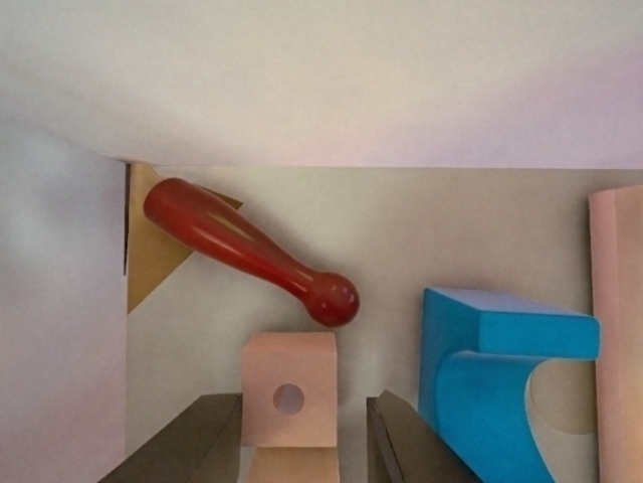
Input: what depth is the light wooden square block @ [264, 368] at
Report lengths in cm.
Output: 6.5
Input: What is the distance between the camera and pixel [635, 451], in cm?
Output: 6.7
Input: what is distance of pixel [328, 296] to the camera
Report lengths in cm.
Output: 6.3
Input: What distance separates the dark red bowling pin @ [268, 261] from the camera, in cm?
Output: 6.5
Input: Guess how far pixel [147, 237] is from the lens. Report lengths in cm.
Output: 8.0
